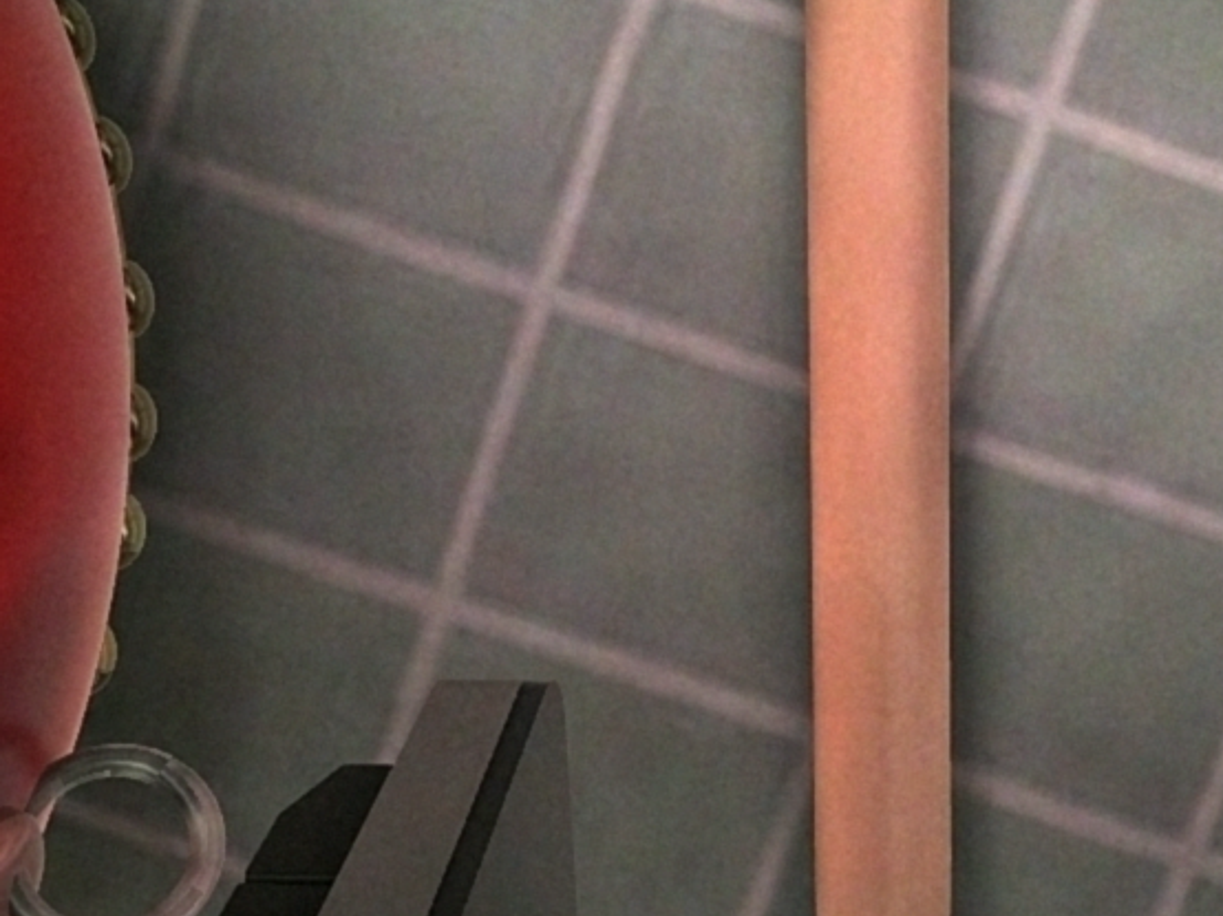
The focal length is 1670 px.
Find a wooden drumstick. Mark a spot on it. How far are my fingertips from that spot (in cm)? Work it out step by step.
Where the fingertips would meet: at (949, 852), depth ~ 10.0 cm
Wooden drumstick: at (855, 146), depth ~ 17.2 cm
Ahead = object depth - fingertip depth = 17.2 - 10.0 = 7.2 cm
Right of the fingertips ~ -0.5 cm
Down from the fingertips ~ -5.2 cm
Distance = sqrt(ahead**2 + right**2 + down**2) = sqrt(7.2**2 + (-0.5)**2 + (-5.2)**2) = 8.9 cm
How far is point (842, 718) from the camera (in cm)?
18.0
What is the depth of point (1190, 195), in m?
0.187
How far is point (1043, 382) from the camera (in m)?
0.189
